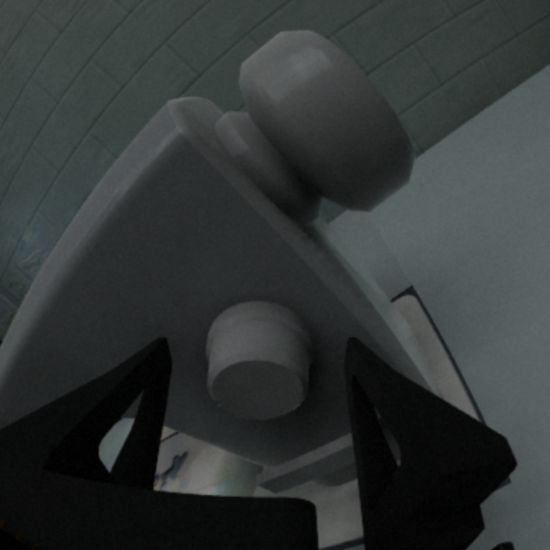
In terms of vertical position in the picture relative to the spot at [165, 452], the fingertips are further up.
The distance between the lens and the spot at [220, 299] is 0.13 m.
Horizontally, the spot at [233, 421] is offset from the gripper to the left.
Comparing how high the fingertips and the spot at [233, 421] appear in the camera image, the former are higher.
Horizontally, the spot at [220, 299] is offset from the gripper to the left.
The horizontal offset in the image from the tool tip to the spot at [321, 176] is 0.02 m to the right.
